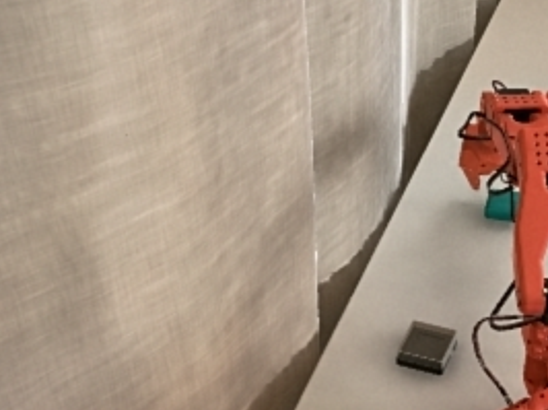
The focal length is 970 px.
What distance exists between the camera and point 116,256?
0.631 metres

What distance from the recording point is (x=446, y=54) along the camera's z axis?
1395mm

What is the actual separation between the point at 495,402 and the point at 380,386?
97 millimetres

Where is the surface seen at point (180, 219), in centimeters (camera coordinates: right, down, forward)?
(-6.2, 1.0, 65.7)

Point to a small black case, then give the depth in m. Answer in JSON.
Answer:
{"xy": [417, 340], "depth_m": 0.820}

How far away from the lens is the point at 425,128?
1.422m

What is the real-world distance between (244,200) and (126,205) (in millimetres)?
119

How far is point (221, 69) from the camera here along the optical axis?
64.9cm

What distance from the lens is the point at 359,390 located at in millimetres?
797

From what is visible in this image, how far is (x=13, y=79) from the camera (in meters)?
0.538

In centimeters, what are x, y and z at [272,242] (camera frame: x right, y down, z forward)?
(0.0, 3.0, 76.7)

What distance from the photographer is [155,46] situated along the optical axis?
58.9 centimetres

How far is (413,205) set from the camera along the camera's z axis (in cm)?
103.2
